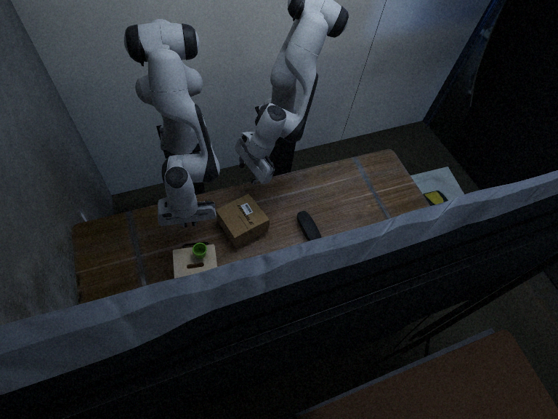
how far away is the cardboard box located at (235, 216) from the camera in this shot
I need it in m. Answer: 1.45
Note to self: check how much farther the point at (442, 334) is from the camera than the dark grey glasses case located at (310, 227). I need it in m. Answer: 0.73
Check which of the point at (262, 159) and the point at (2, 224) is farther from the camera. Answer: point at (262, 159)
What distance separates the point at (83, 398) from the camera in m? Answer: 0.48
